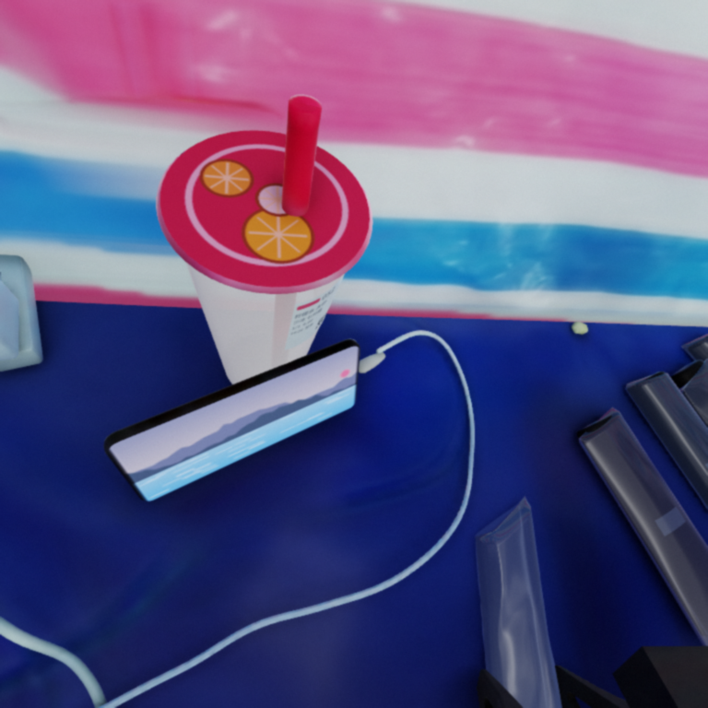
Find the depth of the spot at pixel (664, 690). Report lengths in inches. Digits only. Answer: 6.5
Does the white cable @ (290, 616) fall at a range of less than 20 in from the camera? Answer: yes
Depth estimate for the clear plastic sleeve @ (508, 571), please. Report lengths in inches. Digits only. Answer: 11.6
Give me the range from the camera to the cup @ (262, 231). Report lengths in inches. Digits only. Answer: 7.4
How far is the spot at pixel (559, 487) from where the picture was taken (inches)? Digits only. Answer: 14.1
